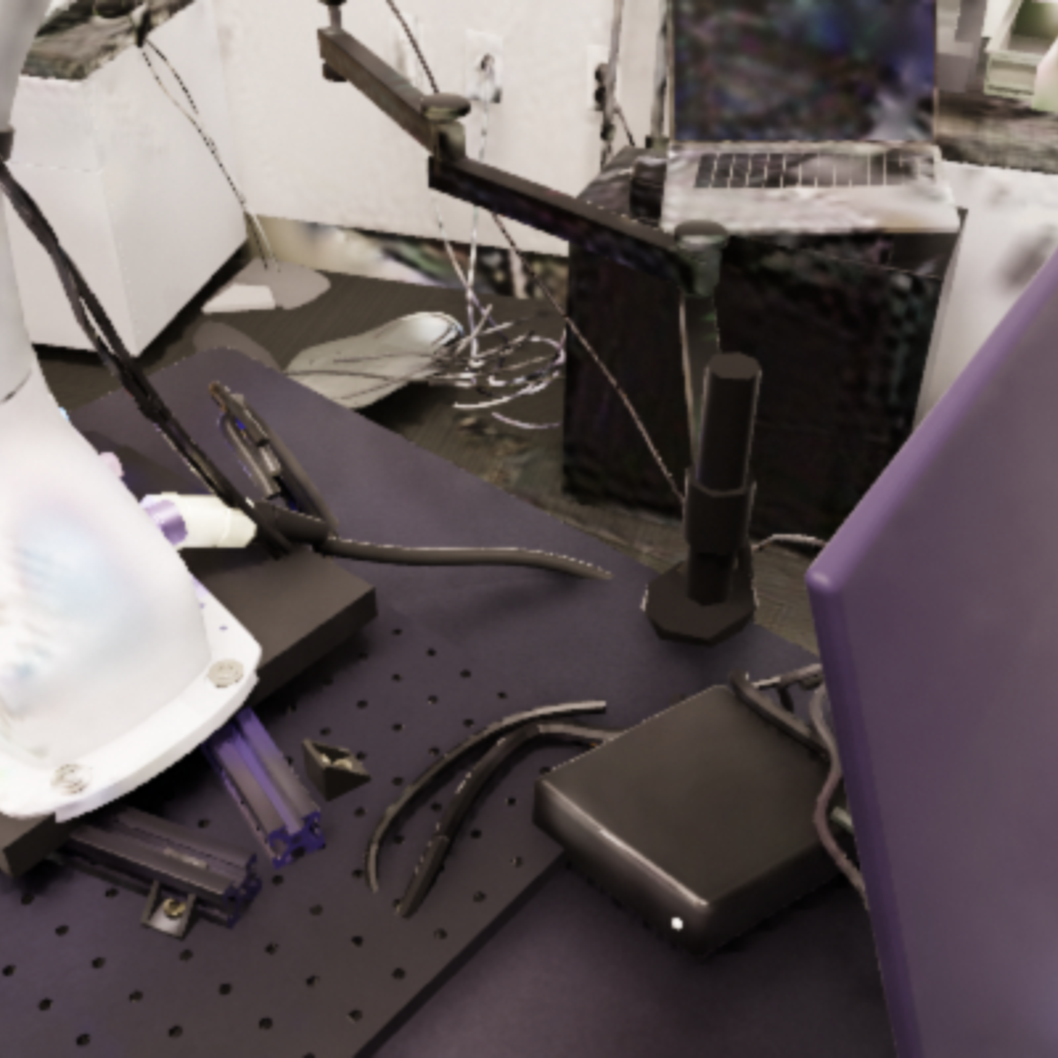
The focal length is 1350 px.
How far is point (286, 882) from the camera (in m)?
0.609
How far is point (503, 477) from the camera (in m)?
2.226
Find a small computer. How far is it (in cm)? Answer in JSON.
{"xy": [726, 789], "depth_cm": 63.0}
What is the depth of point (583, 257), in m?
1.897
